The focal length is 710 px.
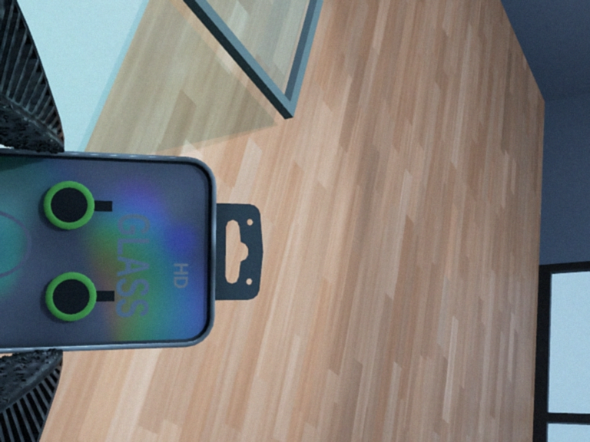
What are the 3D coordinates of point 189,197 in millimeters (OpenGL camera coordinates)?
(-31, 7, -206)

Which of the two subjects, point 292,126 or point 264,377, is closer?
point 264,377

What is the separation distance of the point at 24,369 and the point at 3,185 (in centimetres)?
5.0

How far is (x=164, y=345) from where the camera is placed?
0.659 feet

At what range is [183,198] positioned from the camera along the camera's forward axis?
0.20 m

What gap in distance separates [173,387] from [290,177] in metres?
0.75

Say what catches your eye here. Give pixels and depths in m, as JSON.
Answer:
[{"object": "packet", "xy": [98, 269], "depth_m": 0.197}]

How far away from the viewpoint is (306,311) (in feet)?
6.76

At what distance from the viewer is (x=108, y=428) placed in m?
1.41

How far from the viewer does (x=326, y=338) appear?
2.13 m

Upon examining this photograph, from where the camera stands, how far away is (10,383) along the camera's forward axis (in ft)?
0.55

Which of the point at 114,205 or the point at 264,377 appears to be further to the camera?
the point at 264,377

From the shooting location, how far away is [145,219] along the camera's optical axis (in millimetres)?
202

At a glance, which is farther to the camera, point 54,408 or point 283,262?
point 283,262

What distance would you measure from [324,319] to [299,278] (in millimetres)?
173

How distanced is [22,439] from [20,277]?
47mm

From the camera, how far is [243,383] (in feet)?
5.83

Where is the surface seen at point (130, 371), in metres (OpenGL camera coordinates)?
(-0.341, -0.312, -1.471)
